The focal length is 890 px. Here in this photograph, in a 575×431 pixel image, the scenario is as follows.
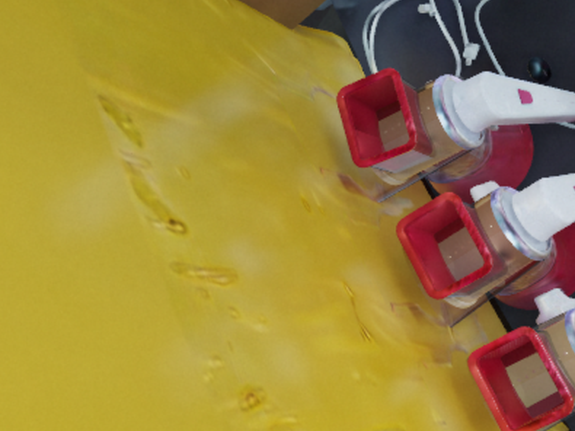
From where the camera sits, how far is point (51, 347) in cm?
36.4

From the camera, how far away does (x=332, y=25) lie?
1847mm

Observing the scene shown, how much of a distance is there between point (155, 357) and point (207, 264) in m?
0.100

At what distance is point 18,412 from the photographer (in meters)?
0.329

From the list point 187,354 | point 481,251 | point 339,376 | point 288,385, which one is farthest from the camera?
point 481,251

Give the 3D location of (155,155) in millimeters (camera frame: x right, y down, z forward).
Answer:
(-79, -36, 529)

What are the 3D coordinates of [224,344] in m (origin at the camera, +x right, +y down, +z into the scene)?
(-0.034, 0.069, 0.475)

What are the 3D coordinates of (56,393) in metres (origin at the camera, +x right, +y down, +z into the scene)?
(-0.093, 0.071, 0.351)

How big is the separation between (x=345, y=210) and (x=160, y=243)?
0.964ft

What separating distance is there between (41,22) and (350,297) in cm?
29.0

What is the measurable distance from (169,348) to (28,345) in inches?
3.60

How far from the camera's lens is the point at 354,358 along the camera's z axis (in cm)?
59.9

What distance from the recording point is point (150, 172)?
513 mm

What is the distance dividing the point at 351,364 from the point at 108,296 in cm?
22.5

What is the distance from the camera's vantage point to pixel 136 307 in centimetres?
42.7

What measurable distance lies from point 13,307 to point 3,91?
13.0 centimetres

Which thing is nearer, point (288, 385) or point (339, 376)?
point (288, 385)

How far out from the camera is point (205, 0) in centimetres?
75.0

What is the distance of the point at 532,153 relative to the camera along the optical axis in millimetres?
879

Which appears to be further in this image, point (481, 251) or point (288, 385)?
point (481, 251)

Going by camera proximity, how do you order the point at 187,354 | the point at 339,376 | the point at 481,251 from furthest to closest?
the point at 481,251
the point at 339,376
the point at 187,354

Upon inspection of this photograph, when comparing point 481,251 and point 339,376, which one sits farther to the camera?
point 481,251

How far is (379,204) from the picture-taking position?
831 millimetres
